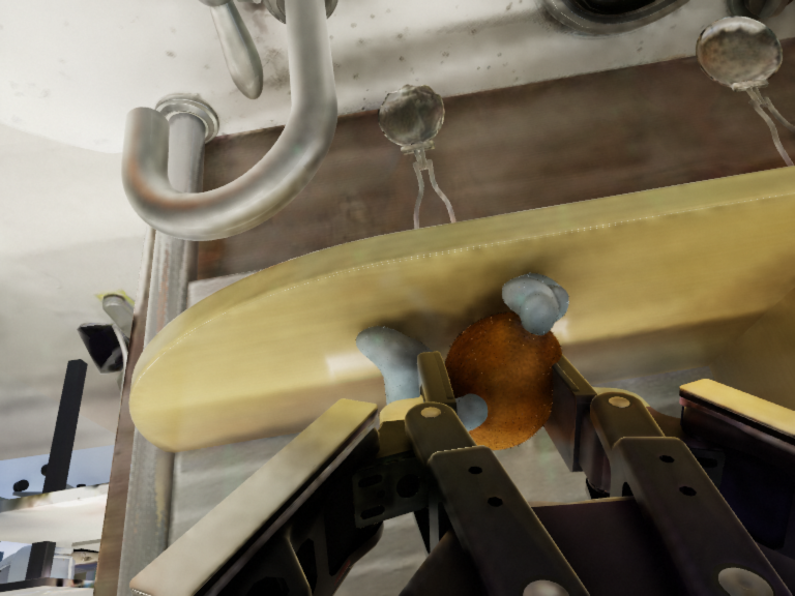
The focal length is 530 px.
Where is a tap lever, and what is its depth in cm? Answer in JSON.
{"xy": [239, 39], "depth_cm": 28.3}
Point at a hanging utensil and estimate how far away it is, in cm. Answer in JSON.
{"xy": [739, 61], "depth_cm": 31.1}
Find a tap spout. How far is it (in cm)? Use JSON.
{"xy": [156, 196], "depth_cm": 20.6}
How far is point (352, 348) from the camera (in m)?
0.18
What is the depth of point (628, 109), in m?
0.39
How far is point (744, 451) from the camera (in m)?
0.11
